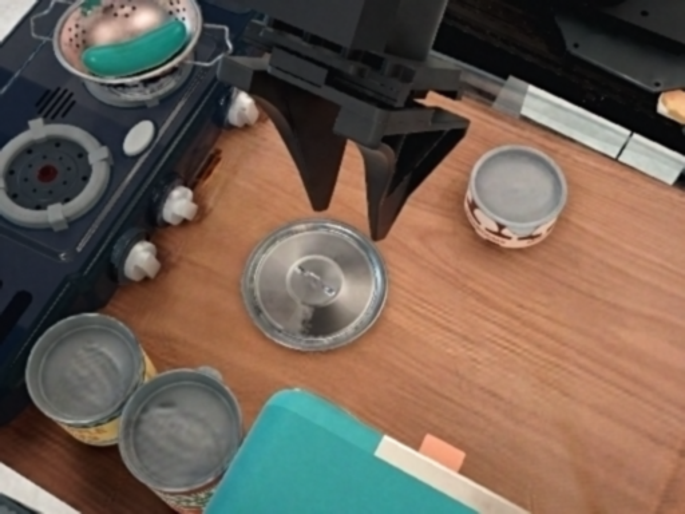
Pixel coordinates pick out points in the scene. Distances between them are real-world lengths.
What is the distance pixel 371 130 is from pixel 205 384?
19.0cm

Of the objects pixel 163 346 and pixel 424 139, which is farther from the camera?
pixel 163 346

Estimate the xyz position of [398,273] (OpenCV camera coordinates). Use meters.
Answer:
(0.038, 0.012, 0.555)

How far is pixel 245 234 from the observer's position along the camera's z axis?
0.569 meters

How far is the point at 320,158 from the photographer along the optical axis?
42.4 centimetres

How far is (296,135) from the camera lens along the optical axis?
1.298 feet

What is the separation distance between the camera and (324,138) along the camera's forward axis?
0.420 m

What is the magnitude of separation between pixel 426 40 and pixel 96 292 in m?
0.285

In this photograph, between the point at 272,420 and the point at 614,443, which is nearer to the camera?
the point at 272,420

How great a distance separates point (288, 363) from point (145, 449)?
0.415 feet

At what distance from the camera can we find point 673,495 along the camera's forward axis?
19.15 inches

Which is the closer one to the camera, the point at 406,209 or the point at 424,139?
the point at 424,139

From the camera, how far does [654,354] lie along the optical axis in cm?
52.7

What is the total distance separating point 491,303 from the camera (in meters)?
0.544

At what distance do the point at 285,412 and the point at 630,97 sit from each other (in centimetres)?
46.3

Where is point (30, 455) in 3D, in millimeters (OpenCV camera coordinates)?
(-195, 124, 499)

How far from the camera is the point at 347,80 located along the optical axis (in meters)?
0.332
